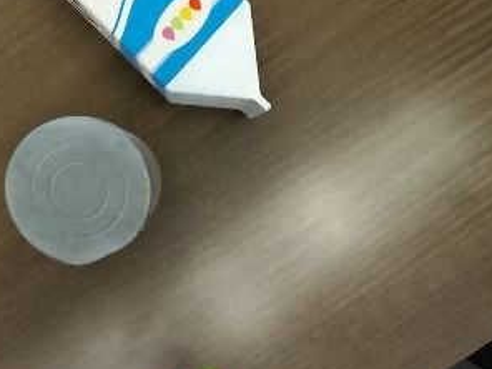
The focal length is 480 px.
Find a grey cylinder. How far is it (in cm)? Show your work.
Pixel: (63, 172)
Edges: (13, 153), (146, 225)
Size in the image = √((146 − 13)² + (225 − 153)²) = 151 px
Physical size ≈ 4.3 cm
Distance = focal length × physical size ÷ size in the image = 480 × 4.3 ÷ 151 = 13.7 cm
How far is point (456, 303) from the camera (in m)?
0.209
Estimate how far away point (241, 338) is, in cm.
20.9
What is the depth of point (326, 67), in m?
0.199
